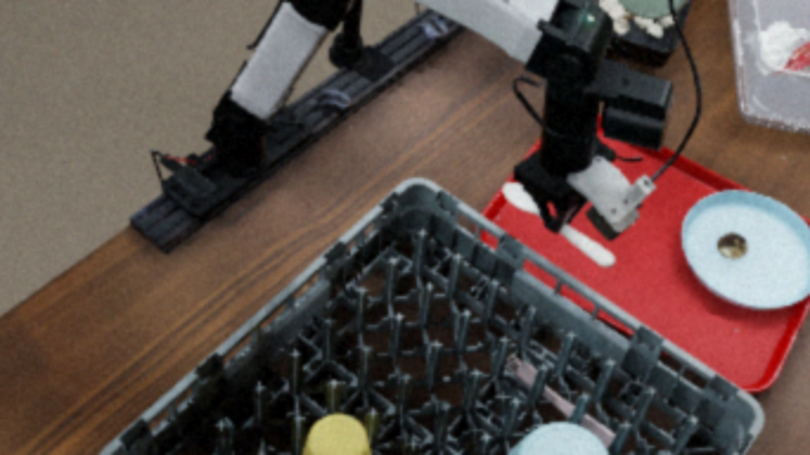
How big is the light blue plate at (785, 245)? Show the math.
True span ≈ 18.1 cm
Opposite edges: (701, 201), (800, 300)
Apparent span = sqrt((800 - 701)^2 + (300 - 201)^2) = 140 px
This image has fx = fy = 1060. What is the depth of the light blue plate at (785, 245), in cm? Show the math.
Distance = focal length * true span / apparent span = 1060 * 18.1 / 140 = 137.0 cm
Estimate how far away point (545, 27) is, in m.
0.985
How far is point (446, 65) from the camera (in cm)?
153.6
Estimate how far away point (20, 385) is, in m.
1.137
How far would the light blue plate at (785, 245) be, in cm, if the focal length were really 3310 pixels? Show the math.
Distance = focal length * true span / apparent span = 3310 * 18.1 / 140 = 427.9 cm
